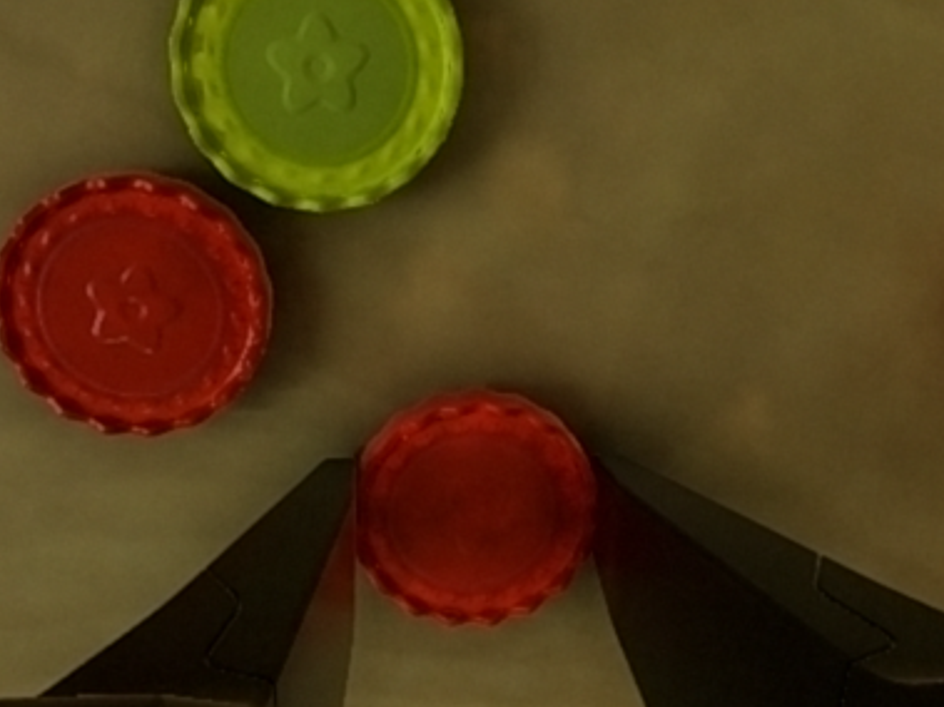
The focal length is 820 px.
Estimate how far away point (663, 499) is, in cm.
9.0
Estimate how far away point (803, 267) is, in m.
0.104
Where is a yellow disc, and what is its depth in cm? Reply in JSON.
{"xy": [357, 41], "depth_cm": 9.0}
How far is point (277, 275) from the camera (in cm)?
10.2
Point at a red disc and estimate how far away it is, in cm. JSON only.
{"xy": [491, 519], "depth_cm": 10.5}
